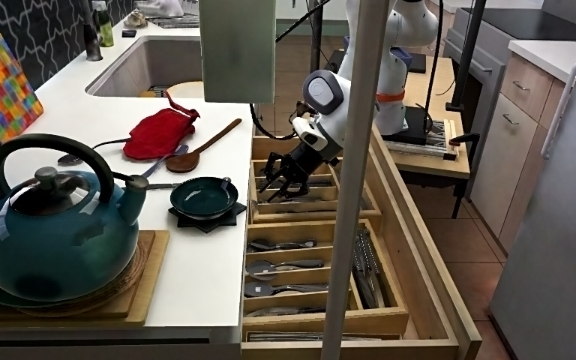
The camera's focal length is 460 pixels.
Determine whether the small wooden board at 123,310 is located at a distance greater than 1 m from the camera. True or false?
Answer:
False.
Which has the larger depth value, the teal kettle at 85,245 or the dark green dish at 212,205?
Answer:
dark green dish
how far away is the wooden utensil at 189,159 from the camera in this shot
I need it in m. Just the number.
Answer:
1.023
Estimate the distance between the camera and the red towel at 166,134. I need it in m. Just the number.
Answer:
1.067
